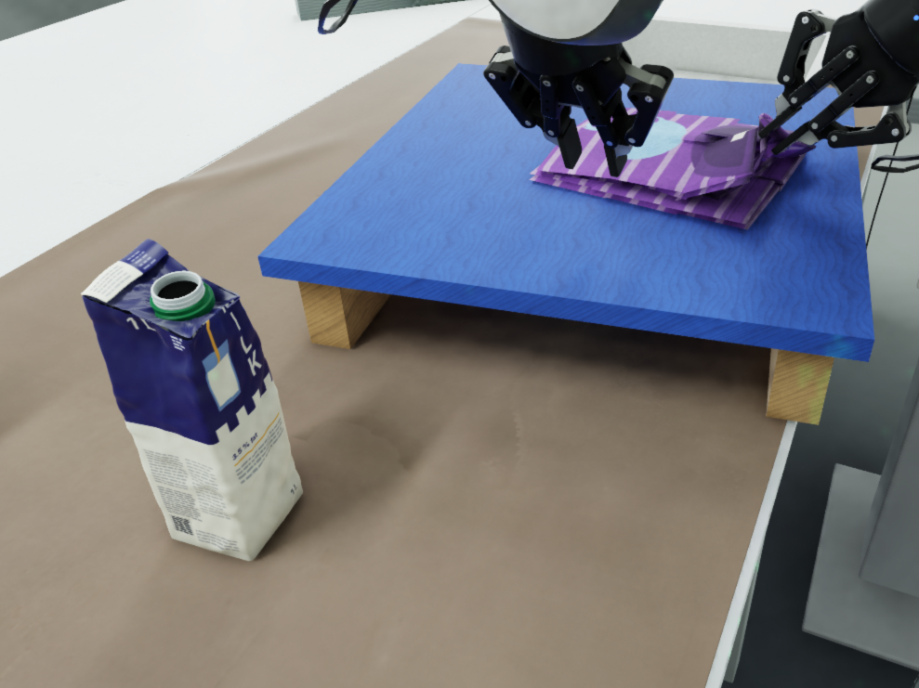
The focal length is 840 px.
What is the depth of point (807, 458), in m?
1.67
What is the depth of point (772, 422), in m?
0.66
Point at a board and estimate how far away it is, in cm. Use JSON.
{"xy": [425, 237], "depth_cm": 71.6}
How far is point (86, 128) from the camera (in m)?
1.22
